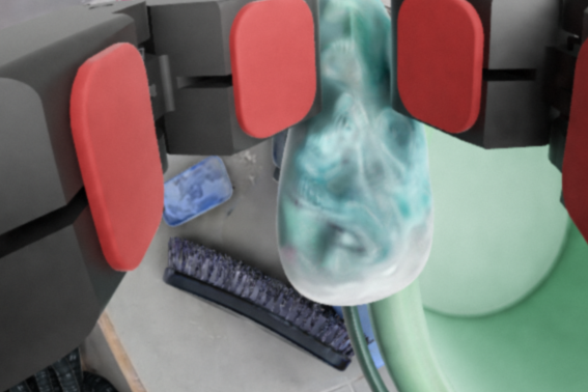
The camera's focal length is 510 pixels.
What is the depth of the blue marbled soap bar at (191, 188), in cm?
46.7
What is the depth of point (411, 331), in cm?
19.8
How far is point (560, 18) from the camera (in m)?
0.11
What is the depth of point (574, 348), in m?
0.36
